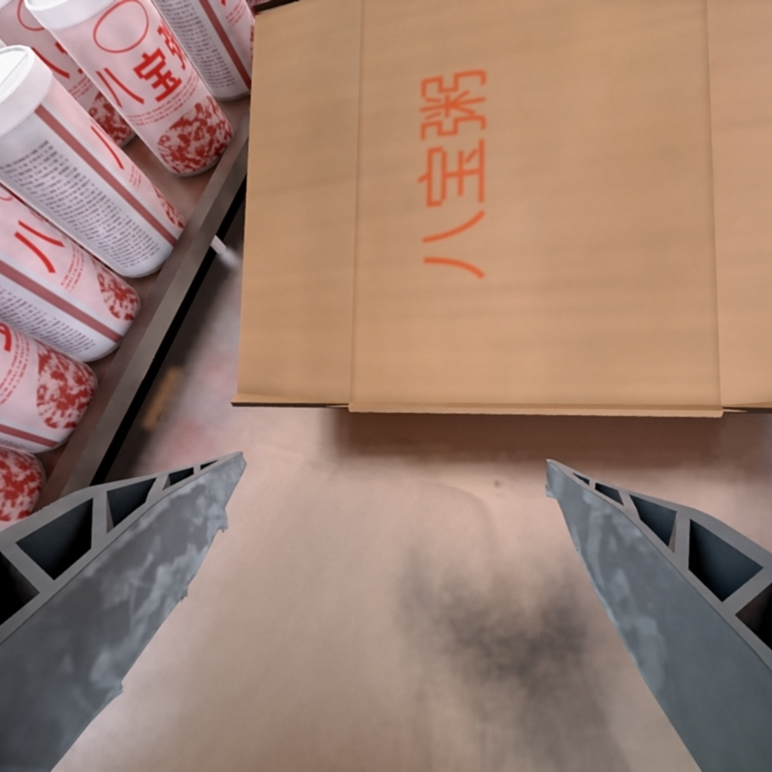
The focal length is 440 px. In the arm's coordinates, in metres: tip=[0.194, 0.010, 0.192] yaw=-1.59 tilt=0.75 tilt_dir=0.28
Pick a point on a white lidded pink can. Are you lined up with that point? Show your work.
White lidded pink can: pixel (128, 33)
Going straight down, the gripper lands at: (452, 528)
Gap right in the image ≈ -0.178 m
Gap up in the image ≈ 0.283 m
Image right, in the arm's axes = (cos(yaw), sin(yaw)) = (cos(-1.59), sin(-1.59)) = (-0.019, -1.000)
Image up, in the arm's axes = (-sin(yaw), cos(yaw)) = (1.000, -0.019)
Move = gap right * image right + gap up * image up = -0.178 * (-0.019, -1.000) + 0.283 * (1.000, -0.019) = (0.286, 0.173) m
Goal = tip + move = (0.194, 0.010) + (0.286, 0.173) = (0.480, 0.183) m
Distance to move = sqrt(0.286^2 + 0.173^2) = 0.334 m
Lined up (within 0.02 m)? 0.334 >= 0.02, so no
